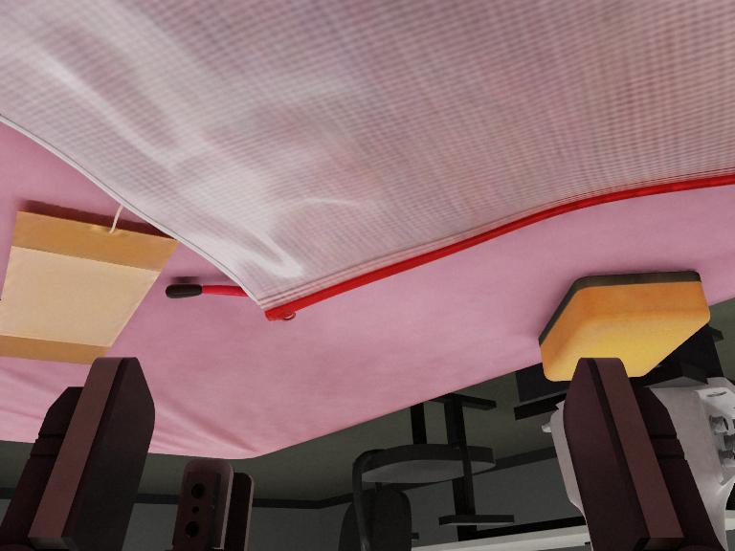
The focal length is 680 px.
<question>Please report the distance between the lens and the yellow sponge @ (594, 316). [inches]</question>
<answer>14.7 in</answer>
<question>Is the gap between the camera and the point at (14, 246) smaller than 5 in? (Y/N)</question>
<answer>N</answer>
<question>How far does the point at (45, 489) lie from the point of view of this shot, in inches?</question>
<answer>4.2 in</answer>
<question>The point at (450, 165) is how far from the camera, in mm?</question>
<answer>262 mm</answer>
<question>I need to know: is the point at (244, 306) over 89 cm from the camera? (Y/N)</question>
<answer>N</answer>
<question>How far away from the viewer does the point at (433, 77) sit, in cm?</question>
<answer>21.4 cm</answer>
